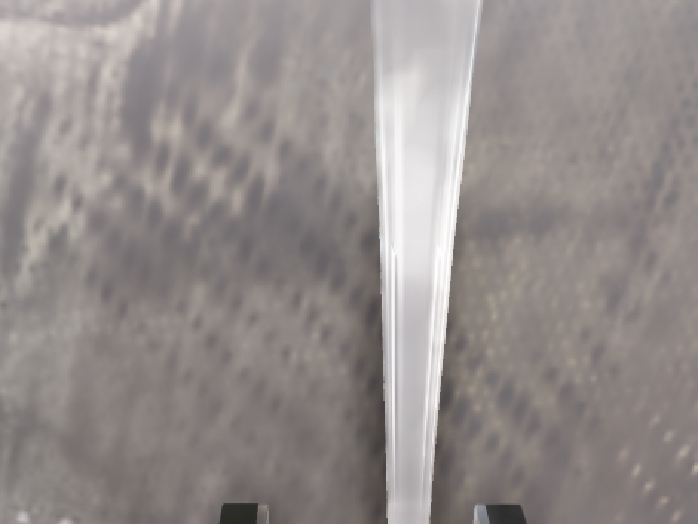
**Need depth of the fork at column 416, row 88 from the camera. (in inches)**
It's about 7.0 in away.

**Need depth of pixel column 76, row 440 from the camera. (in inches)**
It's about 7.8 in away.

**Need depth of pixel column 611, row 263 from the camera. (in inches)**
It's about 7.4 in away.

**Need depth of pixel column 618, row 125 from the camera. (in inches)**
It's about 7.1 in away.

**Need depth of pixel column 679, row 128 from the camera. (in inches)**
It's about 7.1 in away.

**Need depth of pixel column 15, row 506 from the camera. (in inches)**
It's about 7.9 in away.

